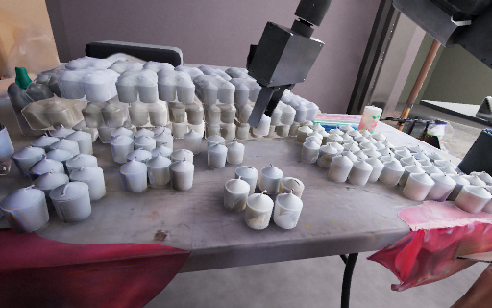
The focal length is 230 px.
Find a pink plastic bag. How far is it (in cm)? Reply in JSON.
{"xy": [410, 260], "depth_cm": 38.4}
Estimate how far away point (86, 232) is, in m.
0.284
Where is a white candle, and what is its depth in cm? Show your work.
Location: (77, 204)
Endpoints: (67, 182), (73, 223)
Span in the image = √((73 - 67)² + (223 - 182)²) = 41 px
Physical span ≈ 5.2 cm
Distance from the camera = focal length × physical span / span in the image = 230 × 5.2 / 41 = 29.2 cm
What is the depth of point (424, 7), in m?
0.271
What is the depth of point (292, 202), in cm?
31.2
